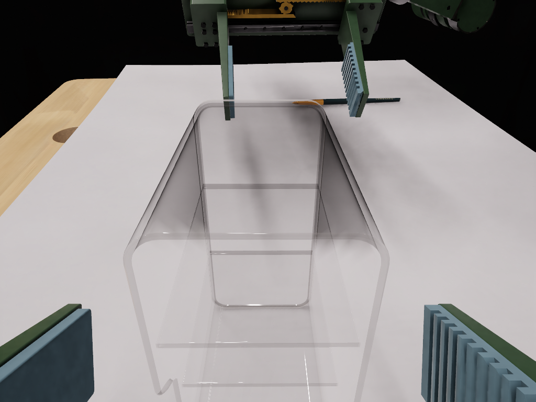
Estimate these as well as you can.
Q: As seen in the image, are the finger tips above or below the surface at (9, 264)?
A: below
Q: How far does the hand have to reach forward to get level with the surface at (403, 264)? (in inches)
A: 6.6
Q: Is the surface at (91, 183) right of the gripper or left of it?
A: left
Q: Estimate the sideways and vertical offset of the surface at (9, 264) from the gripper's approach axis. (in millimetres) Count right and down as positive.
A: -172, 19
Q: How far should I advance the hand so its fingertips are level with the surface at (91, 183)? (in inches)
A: 10.2
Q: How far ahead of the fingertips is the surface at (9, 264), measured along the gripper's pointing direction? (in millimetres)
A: 165
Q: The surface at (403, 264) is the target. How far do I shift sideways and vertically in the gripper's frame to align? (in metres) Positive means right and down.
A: 0.094, 0.020
